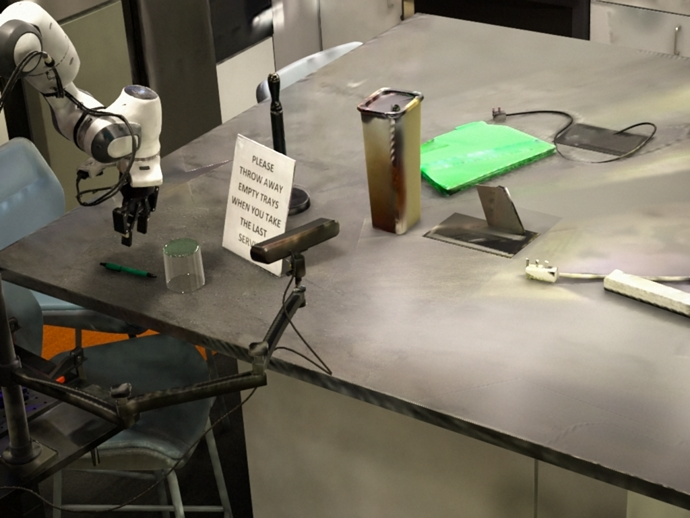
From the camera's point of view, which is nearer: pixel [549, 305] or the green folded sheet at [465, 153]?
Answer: Pixel [549, 305].
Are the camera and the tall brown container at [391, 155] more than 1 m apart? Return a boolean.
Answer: True
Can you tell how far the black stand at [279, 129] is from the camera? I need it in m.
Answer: 3.47 m.
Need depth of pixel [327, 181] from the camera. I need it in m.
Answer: 3.67 m.
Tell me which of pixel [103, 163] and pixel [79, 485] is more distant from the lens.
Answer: Pixel [79, 485].
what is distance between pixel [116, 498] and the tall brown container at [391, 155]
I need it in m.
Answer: 1.47 m.
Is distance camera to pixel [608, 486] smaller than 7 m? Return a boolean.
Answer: True
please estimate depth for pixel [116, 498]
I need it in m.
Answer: 4.24 m.
